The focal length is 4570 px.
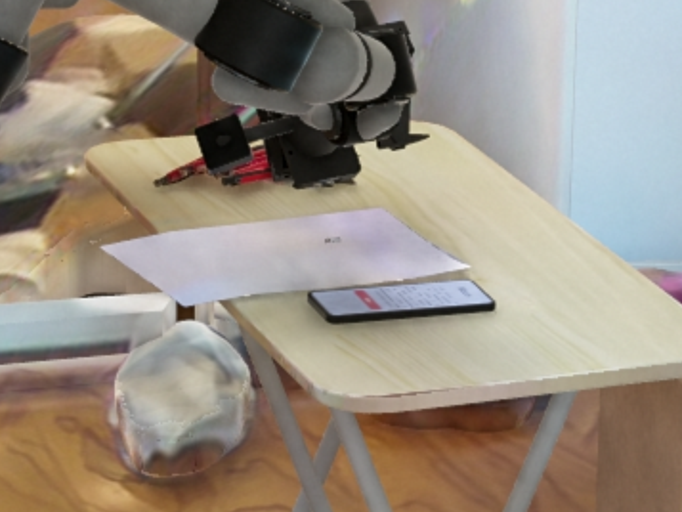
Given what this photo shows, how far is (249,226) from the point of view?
170.32 inches

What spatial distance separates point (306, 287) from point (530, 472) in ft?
0.863

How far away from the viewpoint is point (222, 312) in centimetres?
592.8

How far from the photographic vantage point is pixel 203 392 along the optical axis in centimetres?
567.3

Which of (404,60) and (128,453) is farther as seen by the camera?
(128,453)

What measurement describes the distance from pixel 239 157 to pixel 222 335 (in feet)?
6.379

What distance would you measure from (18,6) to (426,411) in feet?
6.937

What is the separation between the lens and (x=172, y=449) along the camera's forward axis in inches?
220.50

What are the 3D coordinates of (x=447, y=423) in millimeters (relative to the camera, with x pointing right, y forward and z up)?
(136, 5829, -213)

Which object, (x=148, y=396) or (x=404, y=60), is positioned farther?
(x=148, y=396)

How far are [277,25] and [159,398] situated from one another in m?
2.074

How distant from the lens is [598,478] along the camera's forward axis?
4400 mm

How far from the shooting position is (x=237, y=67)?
3.617 meters

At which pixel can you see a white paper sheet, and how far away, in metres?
(170, 268), 4.206 metres

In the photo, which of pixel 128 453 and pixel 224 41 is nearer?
pixel 224 41

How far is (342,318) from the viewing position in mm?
4059

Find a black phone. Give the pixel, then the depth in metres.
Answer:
(342, 302), 4.093 metres

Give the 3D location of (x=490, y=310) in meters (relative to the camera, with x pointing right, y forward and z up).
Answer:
(0.134, 4.100, -0.049)

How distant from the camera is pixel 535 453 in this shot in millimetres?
4134
